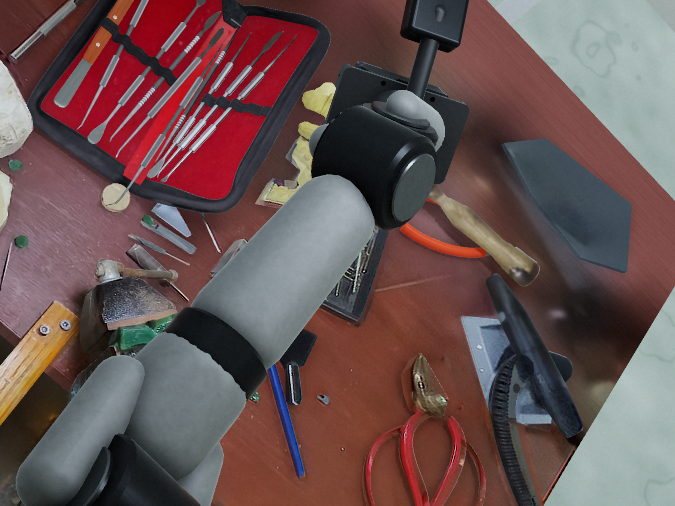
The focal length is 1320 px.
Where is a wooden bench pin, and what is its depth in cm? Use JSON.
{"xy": [7, 390], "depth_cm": 91.7}
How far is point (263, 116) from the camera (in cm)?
104.1
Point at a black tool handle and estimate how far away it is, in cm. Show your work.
Pixel: (511, 311)
Opposite edges: (491, 275), (575, 434)
Span in the image = sqrt((575 - 491)^2 + (434 - 275)^2) = 180 px
Actual span ≈ 15.8 cm
Depth = focal length * actual span / span in the image = 1320 * 15.8 / 180 = 115.9 cm
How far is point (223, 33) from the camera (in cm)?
109.2
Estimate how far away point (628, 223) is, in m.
1.286
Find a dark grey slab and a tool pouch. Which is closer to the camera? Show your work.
Dark grey slab: pixel (574, 193), depth ≈ 125.4 cm
Tool pouch: pixel (227, 178), depth ≈ 101.0 cm
Depths: 101.0 < 125.4
Answer: tool pouch
